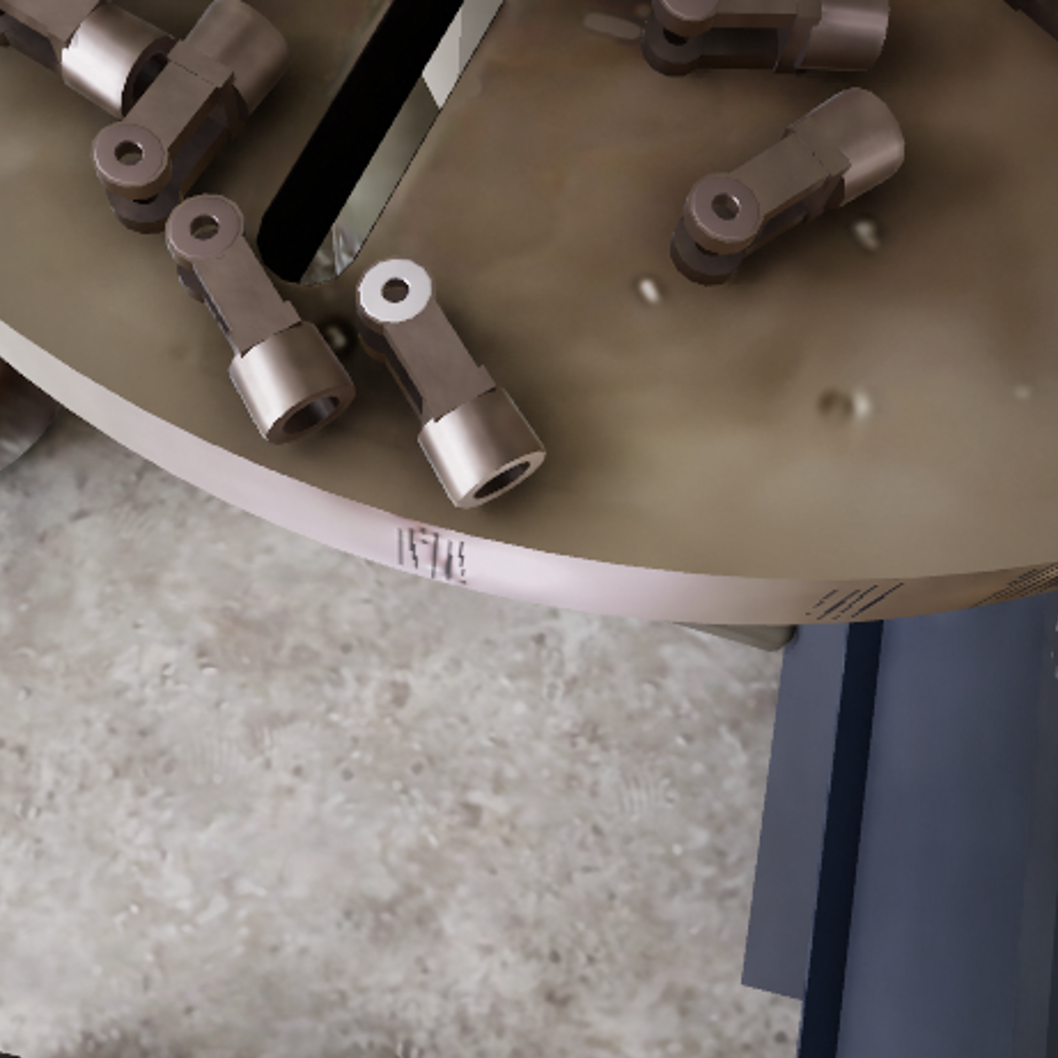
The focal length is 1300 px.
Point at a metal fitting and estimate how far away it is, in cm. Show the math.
Position in the image: (212, 274)
Edges: (193, 197), (318, 430)
Apparent span = sqrt((318 - 193)^2 + (430 - 197)^2) = 264 px
Physical span: about 3.5 cm
Depth = focal length * physical span / apparent span = 1300 * 3.5 / 264 = 17.2 cm
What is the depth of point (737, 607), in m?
0.191
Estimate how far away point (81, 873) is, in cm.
99.7
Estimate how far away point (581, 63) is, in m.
0.194
